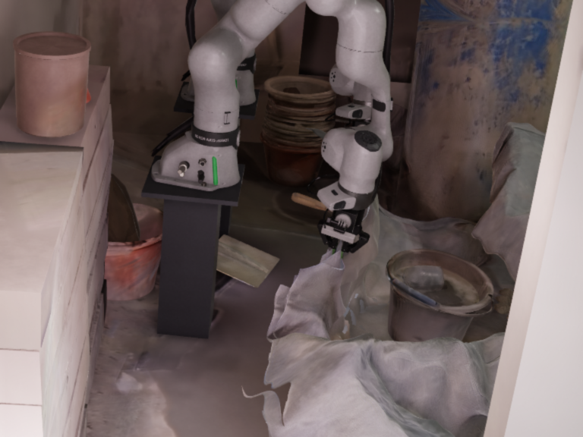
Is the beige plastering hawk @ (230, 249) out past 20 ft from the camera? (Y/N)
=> N.
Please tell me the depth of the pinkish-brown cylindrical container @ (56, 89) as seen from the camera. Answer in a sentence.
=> The pinkish-brown cylindrical container @ (56, 89) sits about 7.9 ft away.
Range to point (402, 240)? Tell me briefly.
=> Estimated at 11.7 ft.
